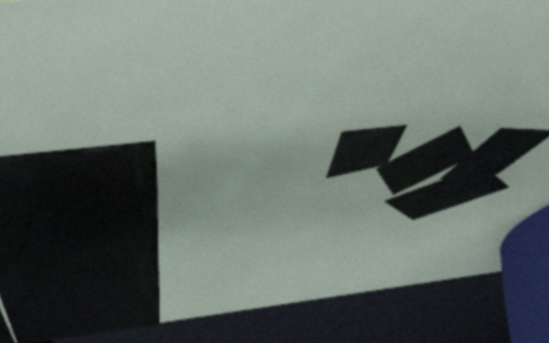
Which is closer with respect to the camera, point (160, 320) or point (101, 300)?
point (101, 300)

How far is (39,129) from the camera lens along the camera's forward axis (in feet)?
0.634

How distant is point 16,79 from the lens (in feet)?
0.585

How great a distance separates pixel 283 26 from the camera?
0.601 ft

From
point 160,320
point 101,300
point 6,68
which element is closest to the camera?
point 6,68

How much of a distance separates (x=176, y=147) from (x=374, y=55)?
0.054 meters

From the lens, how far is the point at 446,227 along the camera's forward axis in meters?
0.276

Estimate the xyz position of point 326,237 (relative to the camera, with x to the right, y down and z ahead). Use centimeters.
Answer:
(1.7, 2.1, 26.5)

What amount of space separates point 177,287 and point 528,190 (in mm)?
117

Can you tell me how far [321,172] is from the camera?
234 millimetres

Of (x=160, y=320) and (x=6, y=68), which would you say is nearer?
(x=6, y=68)

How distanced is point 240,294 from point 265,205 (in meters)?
0.056

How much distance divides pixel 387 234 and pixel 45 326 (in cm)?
11.8

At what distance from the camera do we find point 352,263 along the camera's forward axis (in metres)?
0.284

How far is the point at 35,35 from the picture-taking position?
6.67 inches

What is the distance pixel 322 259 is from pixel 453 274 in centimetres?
6.0

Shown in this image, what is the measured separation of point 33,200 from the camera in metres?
0.215

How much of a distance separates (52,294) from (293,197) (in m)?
0.084

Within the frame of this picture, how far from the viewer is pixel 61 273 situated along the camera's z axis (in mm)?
248

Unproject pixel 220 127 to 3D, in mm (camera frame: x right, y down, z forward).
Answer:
(-13, -11, 207)

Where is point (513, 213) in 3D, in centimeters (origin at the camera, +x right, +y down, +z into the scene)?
(7.9, 1.4, 27.8)

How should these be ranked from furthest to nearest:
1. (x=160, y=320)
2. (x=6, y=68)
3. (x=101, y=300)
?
(x=160, y=320), (x=101, y=300), (x=6, y=68)
